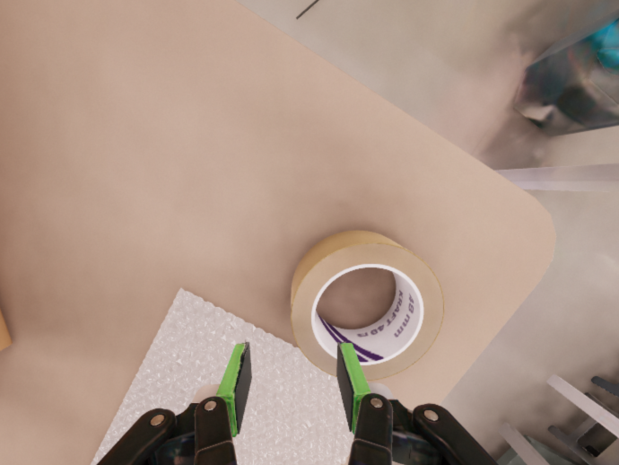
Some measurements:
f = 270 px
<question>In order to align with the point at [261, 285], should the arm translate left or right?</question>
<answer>left</answer>
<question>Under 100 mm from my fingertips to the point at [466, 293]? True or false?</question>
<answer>false</answer>
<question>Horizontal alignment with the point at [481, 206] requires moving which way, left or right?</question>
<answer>right</answer>
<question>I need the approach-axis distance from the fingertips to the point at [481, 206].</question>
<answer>92 mm</answer>
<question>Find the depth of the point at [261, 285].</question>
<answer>240 mm</answer>
